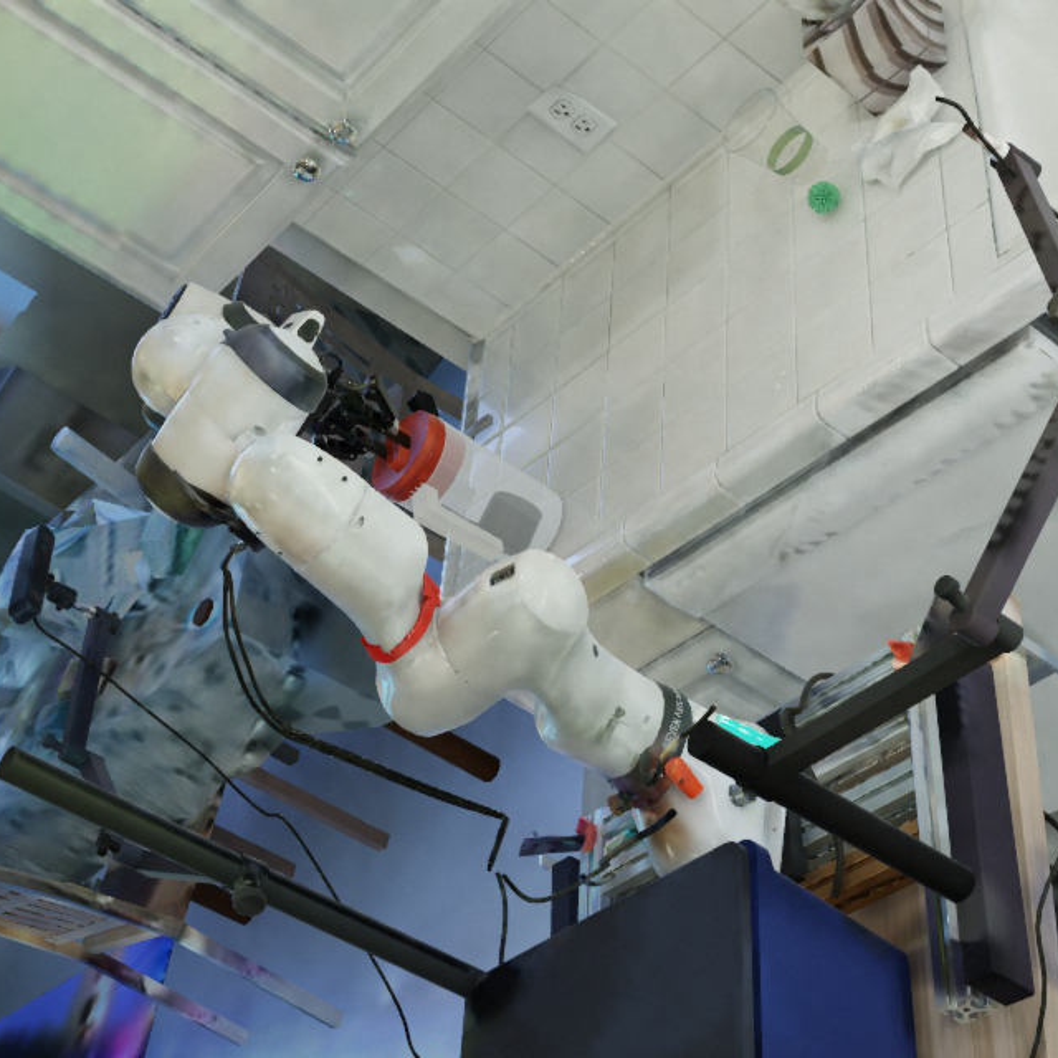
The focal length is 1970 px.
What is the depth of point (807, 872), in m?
1.921
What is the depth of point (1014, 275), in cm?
201.8
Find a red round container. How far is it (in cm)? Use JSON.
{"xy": [415, 470], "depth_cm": 245.3}
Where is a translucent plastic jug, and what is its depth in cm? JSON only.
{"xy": [478, 505], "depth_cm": 248.7}
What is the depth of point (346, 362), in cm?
432.6
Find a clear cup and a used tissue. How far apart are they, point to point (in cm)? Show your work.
Clear cup: at (766, 119), depth: about 246.2 cm
Used tissue: at (906, 111), depth: about 229.4 cm
Gap across the image: about 13.0 cm
Depth gap = 246.2 - 229.4 = 16.8 cm
Straight-line distance = sqrt(gap across the image^2 + depth gap^2) = sqrt(13.0^2 + 16.8^2) = 21.2 cm
